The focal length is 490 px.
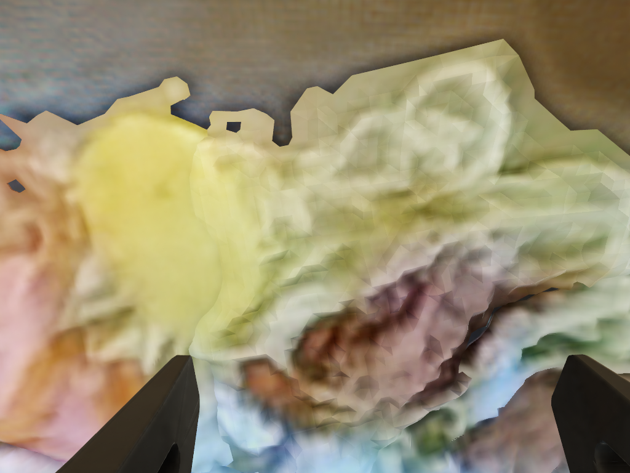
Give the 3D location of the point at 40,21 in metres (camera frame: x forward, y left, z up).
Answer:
(0.097, 0.055, 0.043)

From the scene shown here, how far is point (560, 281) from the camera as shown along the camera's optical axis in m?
0.12

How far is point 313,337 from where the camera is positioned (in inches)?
4.87

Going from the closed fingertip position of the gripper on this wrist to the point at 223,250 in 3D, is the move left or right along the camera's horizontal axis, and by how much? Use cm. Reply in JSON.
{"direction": "left", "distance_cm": 3.6}

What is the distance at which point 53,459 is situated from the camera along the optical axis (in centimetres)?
13.3

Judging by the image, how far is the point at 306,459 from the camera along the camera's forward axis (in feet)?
0.38

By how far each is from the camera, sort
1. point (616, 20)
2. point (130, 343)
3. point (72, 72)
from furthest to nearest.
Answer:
point (130, 343) → point (72, 72) → point (616, 20)

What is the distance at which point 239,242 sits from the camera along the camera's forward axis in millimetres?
126

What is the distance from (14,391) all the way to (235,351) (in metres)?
0.06

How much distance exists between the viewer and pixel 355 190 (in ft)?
0.40

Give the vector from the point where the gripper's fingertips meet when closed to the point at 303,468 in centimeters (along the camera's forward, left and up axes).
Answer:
(2.3, 1.5, -2.9)

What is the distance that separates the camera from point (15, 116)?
0.371ft

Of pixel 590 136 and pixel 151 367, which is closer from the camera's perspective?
pixel 590 136

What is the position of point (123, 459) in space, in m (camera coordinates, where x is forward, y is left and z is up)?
(0.060, 0.024, -0.028)

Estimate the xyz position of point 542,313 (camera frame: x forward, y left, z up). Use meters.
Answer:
(0.129, -0.060, -0.020)

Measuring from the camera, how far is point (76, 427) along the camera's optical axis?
0.12 m

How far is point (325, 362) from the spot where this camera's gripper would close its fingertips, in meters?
0.03

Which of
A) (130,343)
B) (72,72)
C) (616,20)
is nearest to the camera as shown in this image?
(616,20)

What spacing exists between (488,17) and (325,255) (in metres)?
0.06

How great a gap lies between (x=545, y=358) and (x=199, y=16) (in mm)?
119

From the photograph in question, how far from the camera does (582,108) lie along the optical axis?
10.0 centimetres

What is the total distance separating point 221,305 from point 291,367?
2.4 centimetres

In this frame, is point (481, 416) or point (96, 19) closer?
point (96, 19)

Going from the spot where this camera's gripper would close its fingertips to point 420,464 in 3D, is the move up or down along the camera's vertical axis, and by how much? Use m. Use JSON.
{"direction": "down", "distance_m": 0.032}

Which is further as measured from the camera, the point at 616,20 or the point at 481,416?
the point at 481,416

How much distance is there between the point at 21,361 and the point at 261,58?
0.309 feet

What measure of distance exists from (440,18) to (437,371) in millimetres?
81
